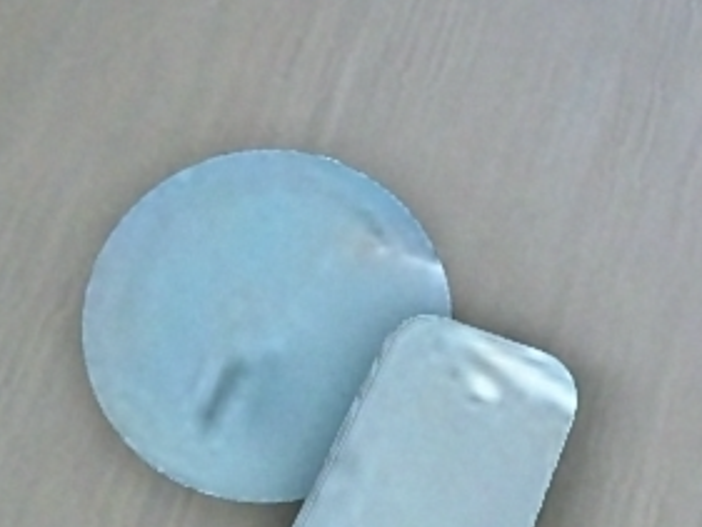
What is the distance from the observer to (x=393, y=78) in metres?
0.194

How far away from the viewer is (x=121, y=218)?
0.183 metres

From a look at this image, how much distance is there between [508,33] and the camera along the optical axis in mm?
198

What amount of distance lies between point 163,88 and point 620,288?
9.9 centimetres

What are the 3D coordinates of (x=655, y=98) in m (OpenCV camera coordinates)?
(0.066, -0.036, 0.196)

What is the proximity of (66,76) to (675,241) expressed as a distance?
0.125 m

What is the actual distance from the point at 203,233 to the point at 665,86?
4.02 inches

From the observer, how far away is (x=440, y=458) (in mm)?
153

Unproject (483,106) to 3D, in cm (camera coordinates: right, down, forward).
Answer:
(2.8, -3.3, 19.3)

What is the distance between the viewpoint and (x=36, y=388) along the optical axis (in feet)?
0.569

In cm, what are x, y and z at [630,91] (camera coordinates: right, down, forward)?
(6.0, -3.7, 19.6)

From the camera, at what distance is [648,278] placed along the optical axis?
18.4cm

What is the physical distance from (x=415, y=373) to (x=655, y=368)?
5.4cm

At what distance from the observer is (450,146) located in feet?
0.624

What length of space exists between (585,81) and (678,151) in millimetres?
25

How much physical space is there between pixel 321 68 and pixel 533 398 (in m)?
0.082

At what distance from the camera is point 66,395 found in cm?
17.3

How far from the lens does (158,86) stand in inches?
7.51
